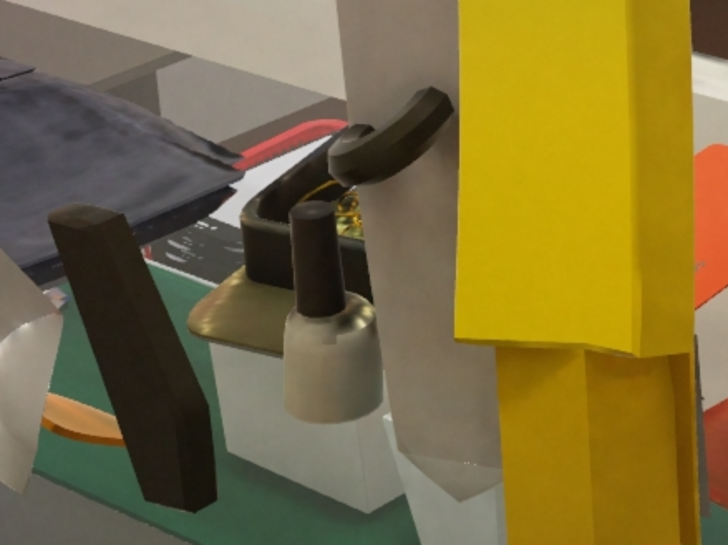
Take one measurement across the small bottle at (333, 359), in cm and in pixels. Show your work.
Physical size ~ 3.5 cm
Opposite edges: (333, 316), (333, 422)
Apparent size = 422 - 316 = 106 px
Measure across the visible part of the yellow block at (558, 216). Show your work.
Physical size ~ 6.8 cm
Opposite edges: (457, 220), (694, 211)
Apparent size = sqrt((694 - 457)**2 + (220 - 211)**2) = 237 px
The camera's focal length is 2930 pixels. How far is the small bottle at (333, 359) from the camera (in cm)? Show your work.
Distance = focal length * physical size / apparent size = 2930 * 3.5 / 106 = 96.7 cm
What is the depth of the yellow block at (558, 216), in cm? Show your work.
Distance = focal length * physical size / apparent size = 2930 * 6.8 / 237 = 84.1 cm
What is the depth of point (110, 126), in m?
1.170
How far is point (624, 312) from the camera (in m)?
0.793
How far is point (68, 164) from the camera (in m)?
1.138
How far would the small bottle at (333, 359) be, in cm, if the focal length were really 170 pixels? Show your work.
Distance = focal length * physical size / apparent size = 170 * 3.5 / 106 = 5.6 cm
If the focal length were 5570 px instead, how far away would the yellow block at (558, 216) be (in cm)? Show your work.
Distance = focal length * physical size / apparent size = 5570 * 6.8 / 237 = 159.8 cm
